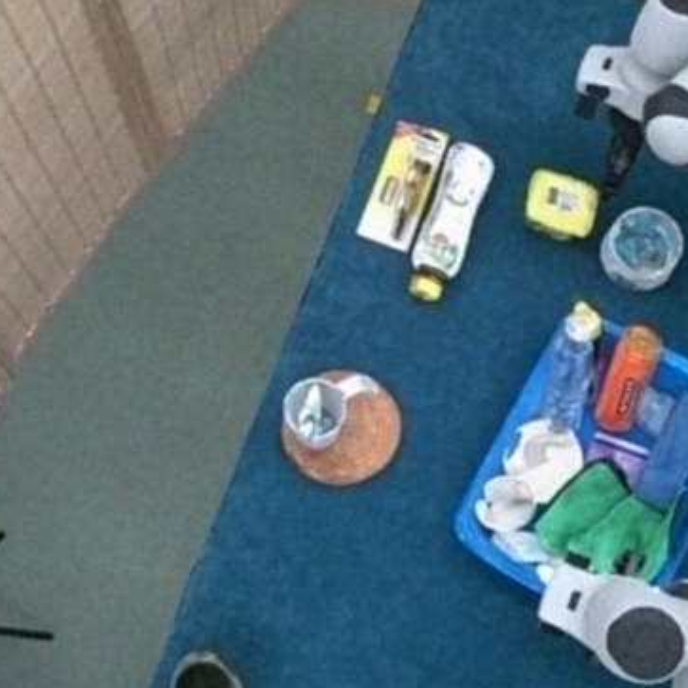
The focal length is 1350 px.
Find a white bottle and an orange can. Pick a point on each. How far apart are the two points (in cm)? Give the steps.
White bottle: at (442, 224), depth: about 184.3 cm
Orange can: at (630, 380), depth: about 175.5 cm
Offset across the image: about 32.0 cm
Depth offset = 184.3 - 175.5 = 8.8 cm
Straight-line distance = sqrt(offset across the image^2 + depth offset^2) = sqrt(32.0^2 + 8.8^2) = 33.2 cm
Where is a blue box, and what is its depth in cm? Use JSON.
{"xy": [687, 427], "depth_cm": 177.7}
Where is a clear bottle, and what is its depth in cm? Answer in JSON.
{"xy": [565, 397], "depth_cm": 176.1}
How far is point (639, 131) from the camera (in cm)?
167.2
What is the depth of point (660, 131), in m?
1.499
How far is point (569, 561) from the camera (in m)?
1.429
